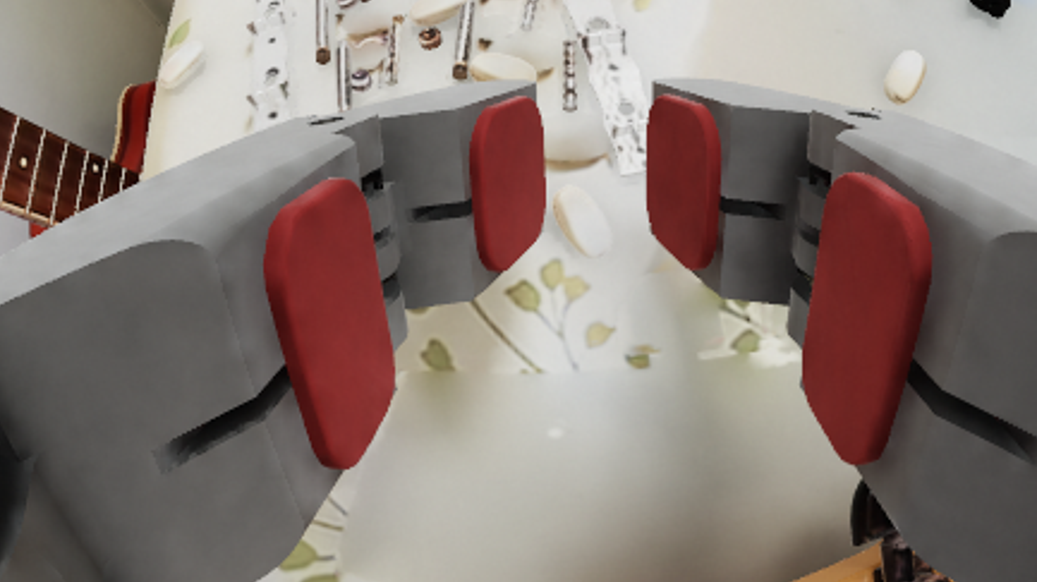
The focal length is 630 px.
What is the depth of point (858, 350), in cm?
6.2
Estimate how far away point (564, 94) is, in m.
0.172
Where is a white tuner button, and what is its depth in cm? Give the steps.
Pixel: (575, 223)
Edges: (562, 189), (602, 255)
Span in pixels = sqrt((602 - 562)^2 + (255 - 189)^2) = 77 px
Physical span: about 2.1 cm
Depth = focal length * physical span / span in pixels = 630 * 2.1 / 77 = 17.2 cm
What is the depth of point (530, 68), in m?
0.170
